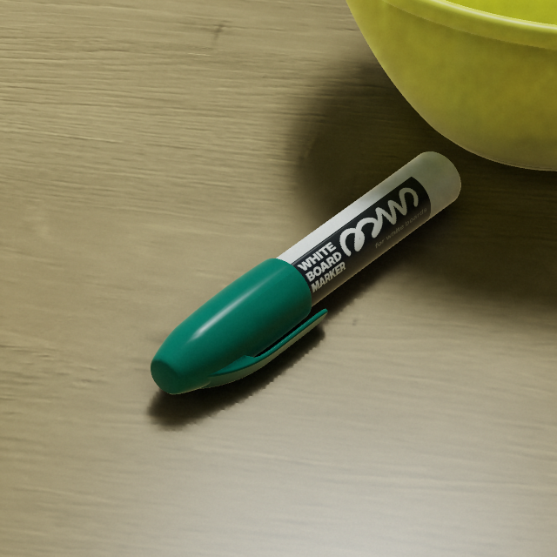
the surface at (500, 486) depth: 0.36 meters
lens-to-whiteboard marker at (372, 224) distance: 0.42 meters
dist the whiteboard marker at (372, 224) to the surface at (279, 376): 0.06 meters
